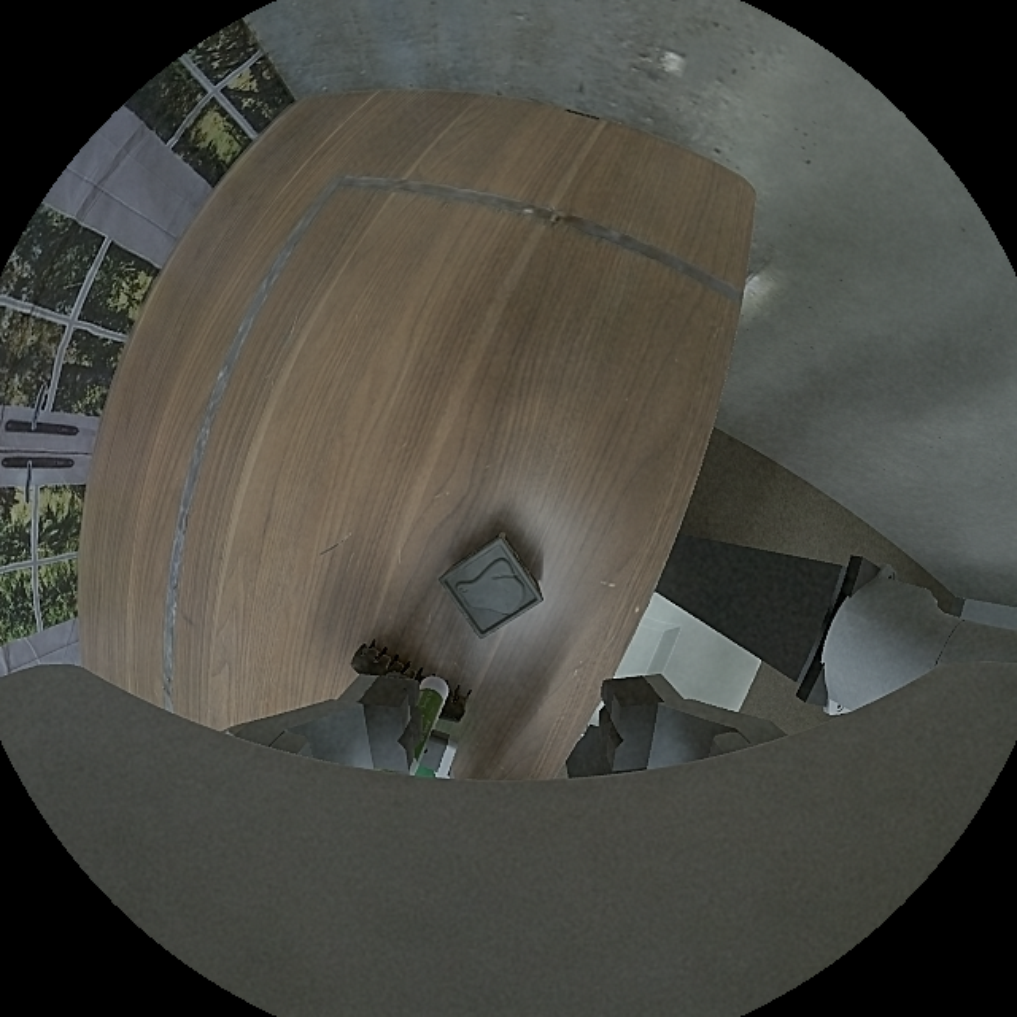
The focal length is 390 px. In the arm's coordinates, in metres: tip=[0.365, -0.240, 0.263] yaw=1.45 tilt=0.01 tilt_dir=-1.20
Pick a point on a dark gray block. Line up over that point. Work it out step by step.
Dark gray block: at (498, 601)
Going straight down, the gripper lands at: (513, 576)
Offset right in the picture ≈ -0.010 m
Offset up in the picture ≈ -0.017 m
Picture right, in the arm's axes = (cos(yaw), sin(yaw)) = (cos(1.45), sin(1.45)) = (0.121, 0.993)
Picture up, in the arm's axes = (-sin(yaw), cos(yaw)) = (-0.993, 0.121)
Move = offset right · picture right + offset up · picture up = -0.010 · (0.121, 0.993) + (-0.017) · (-0.993, 0.121) = (0.016, -0.012) m
New position = tip + move = (0.365, -0.240) + (0.016, -0.012) = (0.381, -0.252) m
Length of the move = √(0.016² + (-0.012)²) = 0.02000 m
Lined up before the move (within 0.02 m)? 0.02000 ≥ 0.02, so no
